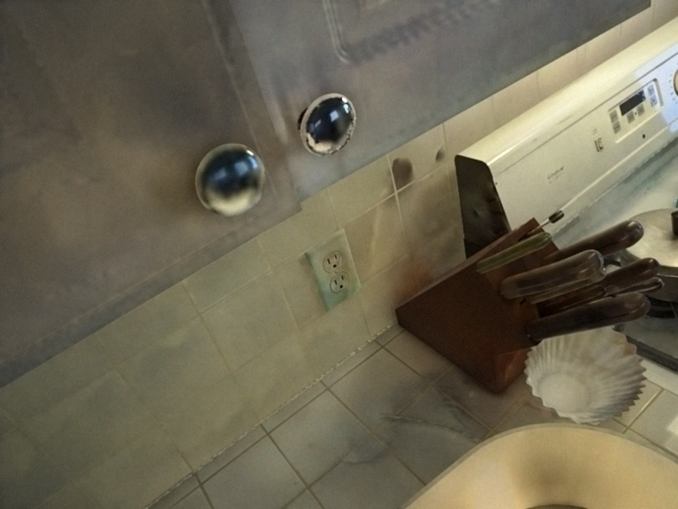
Question: Tell me the distance from the viewpoint to the knife at (540, 327).
(A) 170.0 centimetres
(B) 94.2 centimetres
(C) 52.2 centimetres
Answer: C

Question: Estimate how far the point at (28, 447) lies from the point at (355, 14) in the physical scene.
(A) 124.4 centimetres
(B) 271.2 centimetres
(C) 57.1 centimetres
(D) 26.2 centimetres
Answer: C

Question: Work out how far the point at (496, 297) is from the camera's viewpoint.
(A) 55.5 centimetres
(B) 31.3 centimetres
Answer: A

Question: does the point at (355, 14) sit closer to the lens than the point at (28, 447) does
(A) Yes
(B) No
Answer: A

Question: Quick one: depth of the point at (453, 434)?
(A) 64.3 centimetres
(B) 24.2 centimetres
(C) 39.4 centimetres
(D) 104.8 centimetres
Answer: A

